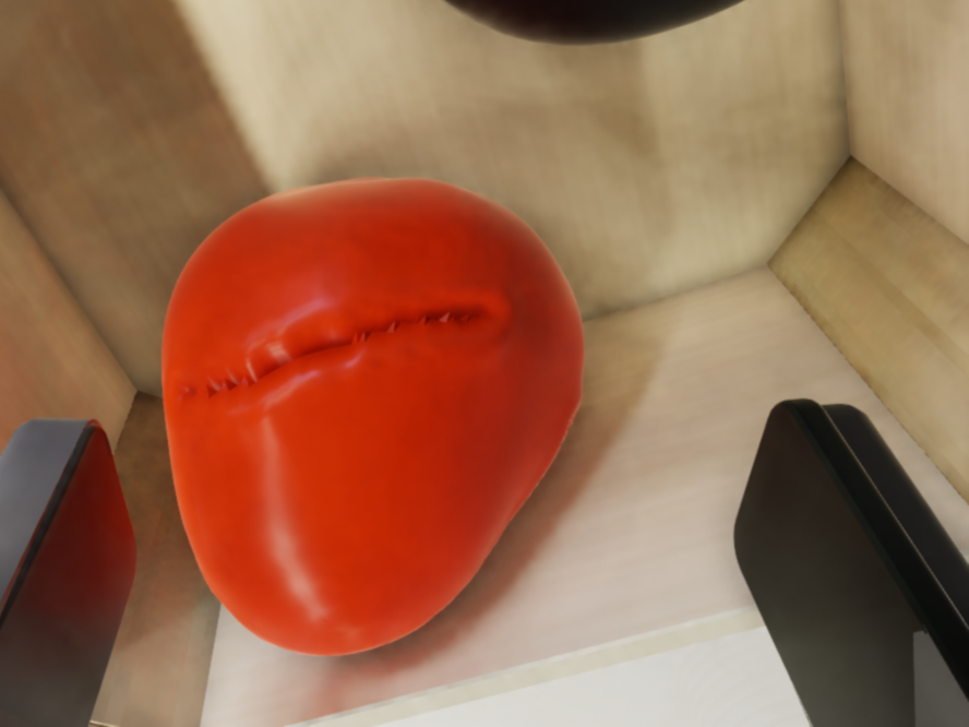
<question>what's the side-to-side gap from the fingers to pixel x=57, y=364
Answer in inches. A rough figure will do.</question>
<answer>Left 2 inches.</answer>
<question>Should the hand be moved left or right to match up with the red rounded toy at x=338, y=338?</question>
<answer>Left.</answer>
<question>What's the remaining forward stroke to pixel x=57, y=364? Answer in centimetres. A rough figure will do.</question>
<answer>4 centimetres.</answer>
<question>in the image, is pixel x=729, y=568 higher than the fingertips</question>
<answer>No.</answer>
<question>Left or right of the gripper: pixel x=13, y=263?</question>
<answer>Left.</answer>
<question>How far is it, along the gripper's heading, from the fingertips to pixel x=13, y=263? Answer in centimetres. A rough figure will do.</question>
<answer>5 centimetres.</answer>
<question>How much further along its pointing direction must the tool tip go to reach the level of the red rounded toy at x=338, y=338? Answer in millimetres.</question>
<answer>8 millimetres.</answer>
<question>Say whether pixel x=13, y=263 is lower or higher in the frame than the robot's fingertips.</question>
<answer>Higher.</answer>
